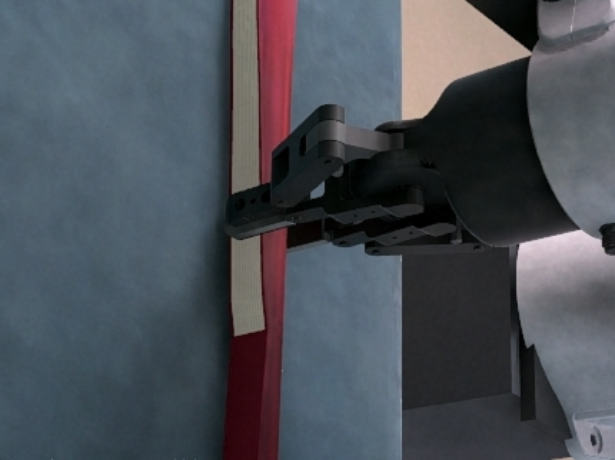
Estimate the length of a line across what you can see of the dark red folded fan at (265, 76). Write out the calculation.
Physical size ≈ 3.1 cm
Opposite edges: (230, 75), (291, 77)
Apparent size = √((291 - 230)² + (77 - 75)²) = 61 px
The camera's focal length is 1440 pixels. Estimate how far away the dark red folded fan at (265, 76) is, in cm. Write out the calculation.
Distance from the camera = focal length × physical size / apparent size = 1440 × 3.1 / 61 = 73.2 cm
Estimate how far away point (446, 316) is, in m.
0.92
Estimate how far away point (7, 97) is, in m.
0.60
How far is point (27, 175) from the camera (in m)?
0.60
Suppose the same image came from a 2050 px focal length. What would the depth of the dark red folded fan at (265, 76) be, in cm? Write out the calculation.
Distance from the camera = focal length × physical size / apparent size = 2050 × 3.1 / 61 = 104.2 cm
